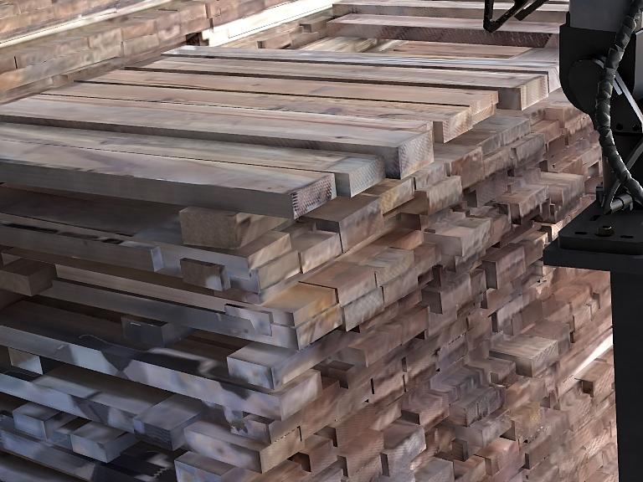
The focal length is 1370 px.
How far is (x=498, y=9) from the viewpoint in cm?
176.4

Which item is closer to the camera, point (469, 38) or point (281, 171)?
point (281, 171)

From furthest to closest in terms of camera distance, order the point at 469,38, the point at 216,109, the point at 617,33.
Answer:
the point at 469,38, the point at 216,109, the point at 617,33

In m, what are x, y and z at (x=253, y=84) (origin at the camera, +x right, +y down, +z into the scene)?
(-0.072, -0.166, 1.449)

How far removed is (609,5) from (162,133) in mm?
459

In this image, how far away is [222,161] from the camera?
1.177 metres

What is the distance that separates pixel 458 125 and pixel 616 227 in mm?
271

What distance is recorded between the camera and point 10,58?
153.5 centimetres

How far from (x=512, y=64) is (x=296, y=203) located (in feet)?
1.404

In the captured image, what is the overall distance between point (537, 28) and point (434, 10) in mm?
226

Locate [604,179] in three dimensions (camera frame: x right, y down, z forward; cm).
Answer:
(21.9, -4.8, 106.4)

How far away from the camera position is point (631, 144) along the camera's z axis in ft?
3.375

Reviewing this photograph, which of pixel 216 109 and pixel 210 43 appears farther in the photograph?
pixel 210 43

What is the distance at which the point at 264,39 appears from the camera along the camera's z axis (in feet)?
5.976

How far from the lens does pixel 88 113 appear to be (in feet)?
4.491

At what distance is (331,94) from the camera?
53.84 inches

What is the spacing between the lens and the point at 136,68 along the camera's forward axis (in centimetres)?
159.6

